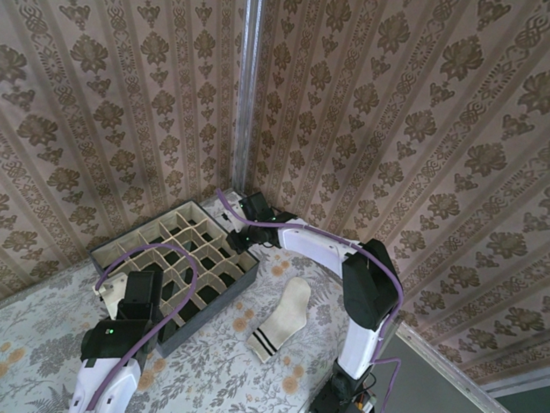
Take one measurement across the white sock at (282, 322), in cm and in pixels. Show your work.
Real span ≈ 27.1 cm
Endpoints: (258, 356), (309, 286)
Span in pixels = sqrt((309 - 258)^2 + (356 - 286)^2) = 87 px
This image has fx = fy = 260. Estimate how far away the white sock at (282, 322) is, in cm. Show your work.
Depth = focal length * real span / span in pixels = 260 * 27.1 / 87 = 81.0 cm
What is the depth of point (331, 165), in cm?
79.3
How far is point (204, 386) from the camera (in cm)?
65.2
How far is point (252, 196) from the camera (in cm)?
64.0
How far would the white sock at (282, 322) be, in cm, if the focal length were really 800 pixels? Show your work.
Depth = focal length * real span / span in pixels = 800 * 27.1 / 87 = 249.2 cm
